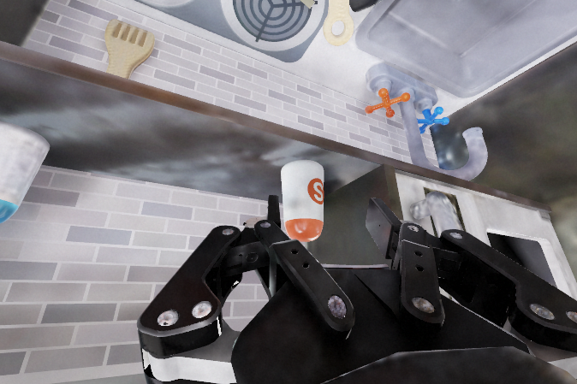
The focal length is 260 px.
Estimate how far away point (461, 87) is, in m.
0.405
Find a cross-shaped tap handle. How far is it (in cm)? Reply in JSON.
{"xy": [389, 102], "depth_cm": 35.3}
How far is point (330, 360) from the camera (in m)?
0.064
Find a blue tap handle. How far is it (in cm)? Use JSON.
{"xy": [429, 116], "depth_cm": 39.2}
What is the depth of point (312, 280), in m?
0.082
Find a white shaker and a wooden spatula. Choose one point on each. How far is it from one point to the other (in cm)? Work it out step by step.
White shaker: at (310, 193), depth ≈ 18.5 cm
Wooden spatula: at (139, 42), depth ≈ 27.7 cm
Difference in the image plane ≈ 23.8 cm
Depth difference = 27.7 - 18.5 = 9.2 cm
Total distance = √(difference in the image plane² + depth difference²) = √(23.8² + 9.2²) = 25.5 cm
